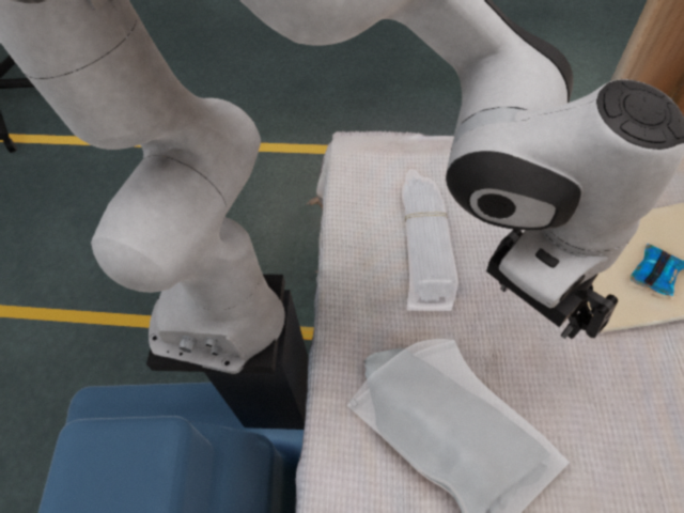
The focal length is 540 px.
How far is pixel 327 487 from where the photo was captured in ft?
2.529

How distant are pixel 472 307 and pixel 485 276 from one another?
0.067 metres

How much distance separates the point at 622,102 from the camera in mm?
402

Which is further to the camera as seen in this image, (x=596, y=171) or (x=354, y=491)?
(x=354, y=491)

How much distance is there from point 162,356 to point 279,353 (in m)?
0.186

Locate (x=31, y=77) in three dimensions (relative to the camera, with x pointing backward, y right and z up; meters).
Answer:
(-0.454, -0.261, 0.151)

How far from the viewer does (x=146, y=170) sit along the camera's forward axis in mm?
572

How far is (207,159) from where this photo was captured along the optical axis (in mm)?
585

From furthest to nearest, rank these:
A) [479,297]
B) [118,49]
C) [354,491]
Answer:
[479,297]
[354,491]
[118,49]

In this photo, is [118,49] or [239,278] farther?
[239,278]

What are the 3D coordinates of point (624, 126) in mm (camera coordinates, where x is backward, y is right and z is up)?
(-391, 204, 94)

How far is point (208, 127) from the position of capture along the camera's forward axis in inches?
22.25

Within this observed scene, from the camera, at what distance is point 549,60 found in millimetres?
486

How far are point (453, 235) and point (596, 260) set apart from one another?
1.657 ft

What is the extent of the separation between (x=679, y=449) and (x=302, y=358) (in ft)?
2.194

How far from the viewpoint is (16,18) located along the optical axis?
0.407 m

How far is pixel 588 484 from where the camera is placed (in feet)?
2.477
